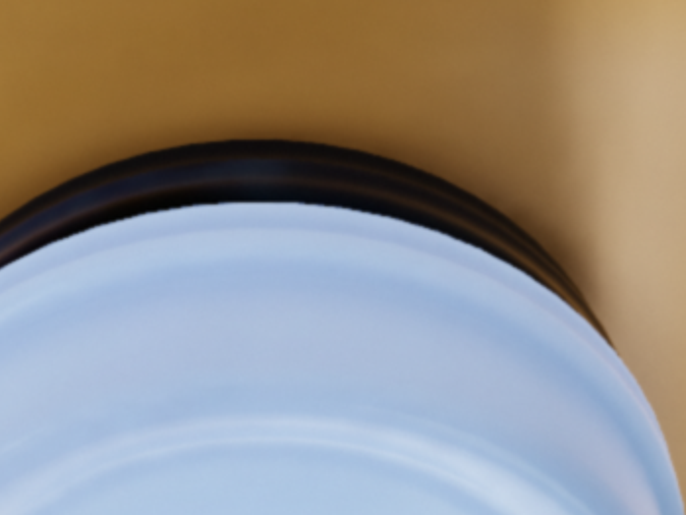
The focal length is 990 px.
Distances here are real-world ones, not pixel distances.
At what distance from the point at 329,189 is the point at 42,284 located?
26 millimetres

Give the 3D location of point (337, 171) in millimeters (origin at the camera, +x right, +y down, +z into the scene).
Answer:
(-1, -8, 88)

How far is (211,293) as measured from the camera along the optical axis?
74mm

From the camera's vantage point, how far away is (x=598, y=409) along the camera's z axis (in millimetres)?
83

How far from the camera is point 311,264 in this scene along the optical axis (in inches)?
2.99

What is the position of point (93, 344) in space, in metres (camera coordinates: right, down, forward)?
(-0.018, 0.006, 0.071)

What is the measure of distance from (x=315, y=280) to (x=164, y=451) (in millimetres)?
17

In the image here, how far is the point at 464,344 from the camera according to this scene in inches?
2.98

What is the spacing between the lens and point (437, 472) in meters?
0.075

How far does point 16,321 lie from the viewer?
0.076 m

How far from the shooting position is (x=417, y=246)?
8.0 cm

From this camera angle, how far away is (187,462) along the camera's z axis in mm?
73

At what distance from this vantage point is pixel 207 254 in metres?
0.075

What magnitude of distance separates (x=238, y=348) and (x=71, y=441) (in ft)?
0.043

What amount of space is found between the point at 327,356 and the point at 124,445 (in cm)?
1.5

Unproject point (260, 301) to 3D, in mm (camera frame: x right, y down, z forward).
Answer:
(-6, 3, 73)
